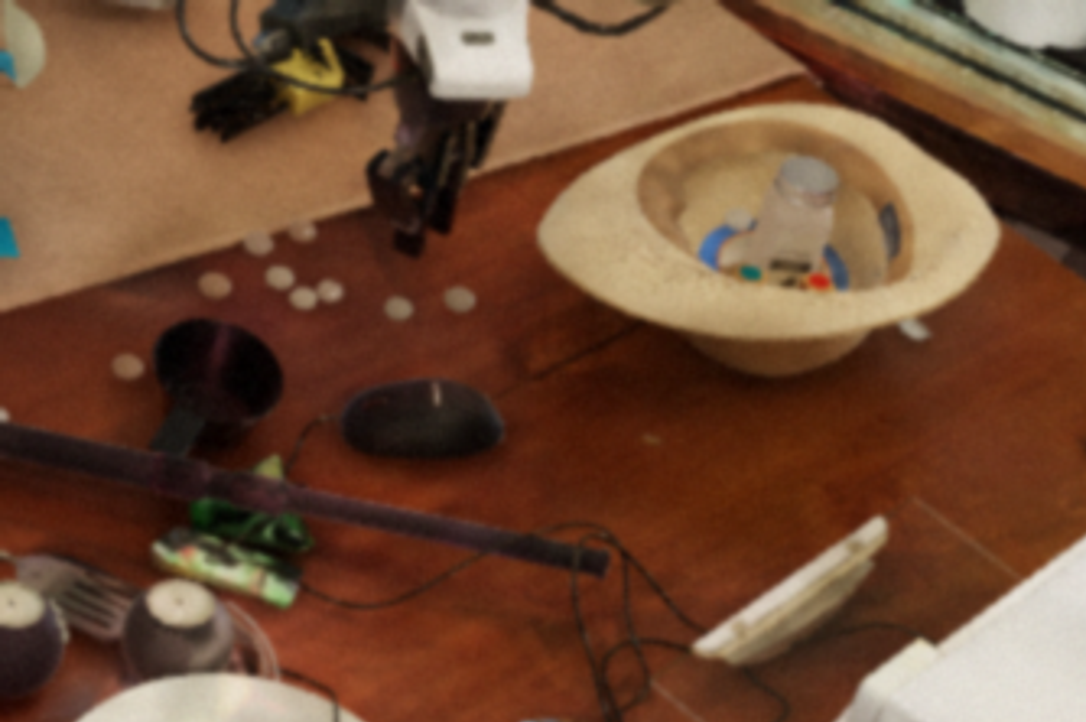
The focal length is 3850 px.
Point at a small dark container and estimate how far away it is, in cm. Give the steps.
Location: (212, 414)
Edge pixels: (156, 384), (282, 392)
Apparent size = √((282 − 156)² + (392 − 384)²) = 126 px
Physical size ≈ 8.4 cm
Distance = focal length × physical size / apparent size = 3850 × 8.4 / 126 = 256.7 cm
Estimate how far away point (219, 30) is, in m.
2.838
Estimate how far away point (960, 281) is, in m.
2.591
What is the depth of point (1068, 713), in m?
2.200
